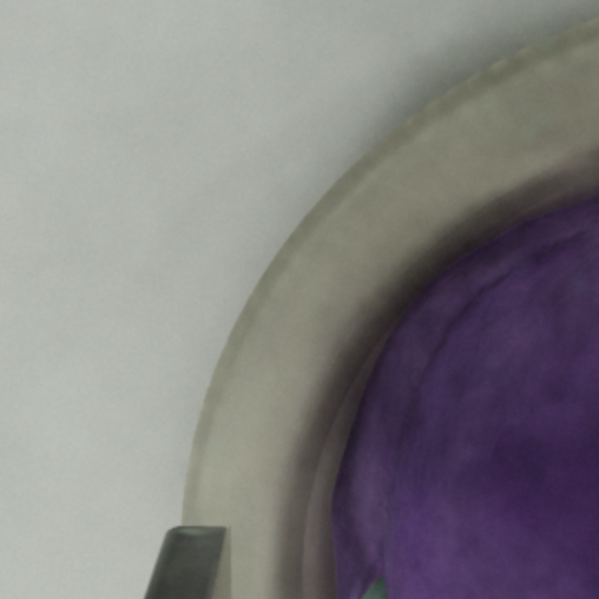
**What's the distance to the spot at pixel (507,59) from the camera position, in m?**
0.163 metres

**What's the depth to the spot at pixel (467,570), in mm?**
148 millimetres

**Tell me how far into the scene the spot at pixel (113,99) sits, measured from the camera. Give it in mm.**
218 millimetres

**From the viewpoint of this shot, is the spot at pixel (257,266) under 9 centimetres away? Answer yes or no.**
No

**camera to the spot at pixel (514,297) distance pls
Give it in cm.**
15.4 centimetres

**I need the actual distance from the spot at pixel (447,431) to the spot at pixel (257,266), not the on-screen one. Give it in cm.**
6.9 centimetres

